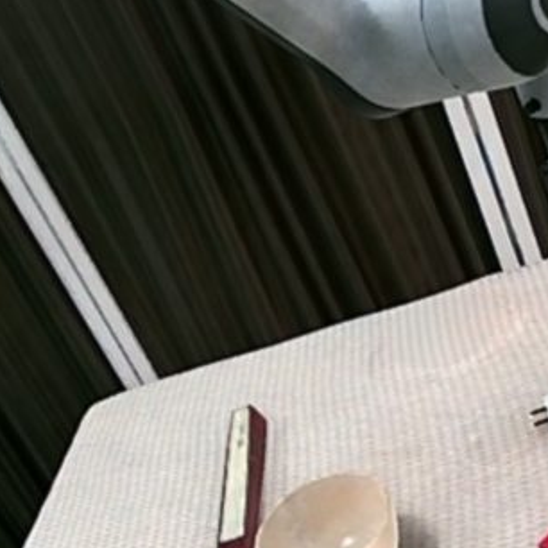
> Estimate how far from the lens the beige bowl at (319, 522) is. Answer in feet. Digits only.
2.8
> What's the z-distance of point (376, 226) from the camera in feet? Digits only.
4.5
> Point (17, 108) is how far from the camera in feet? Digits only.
4.4
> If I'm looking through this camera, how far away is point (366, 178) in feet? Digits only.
4.4
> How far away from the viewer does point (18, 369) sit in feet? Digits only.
4.9
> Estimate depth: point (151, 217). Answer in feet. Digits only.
4.6
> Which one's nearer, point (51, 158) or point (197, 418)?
point (197, 418)
